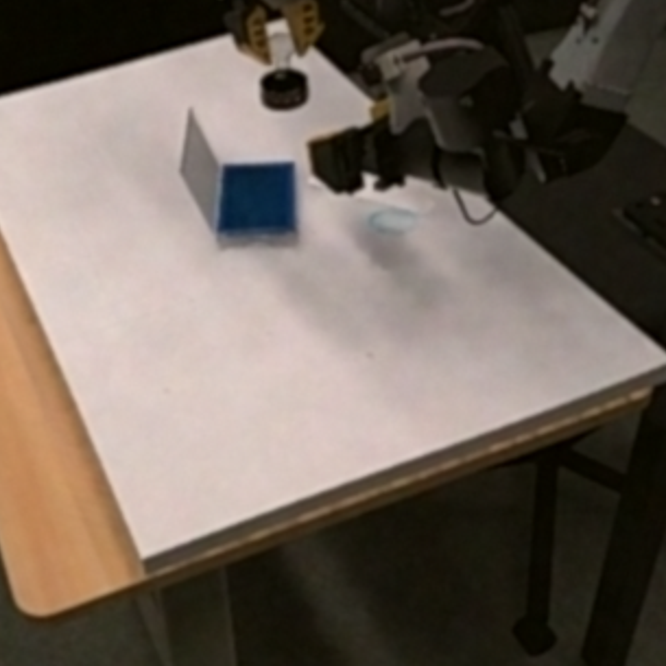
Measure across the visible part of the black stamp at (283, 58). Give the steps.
Real size: about 7.1 cm
Edges: (283, 33), (283, 102)
Size in the image = 102 - 33 = 69 px
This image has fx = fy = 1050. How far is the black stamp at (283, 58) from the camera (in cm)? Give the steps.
Depth = focal length * real size / size in the image = 1050 * 7.1 / 69 = 108.0 cm
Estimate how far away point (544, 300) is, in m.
1.003
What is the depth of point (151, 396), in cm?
95.3
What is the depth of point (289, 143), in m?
1.271
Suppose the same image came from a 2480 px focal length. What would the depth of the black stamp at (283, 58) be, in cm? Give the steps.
Depth = focal length * real size / size in the image = 2480 * 7.1 / 69 = 255.2 cm
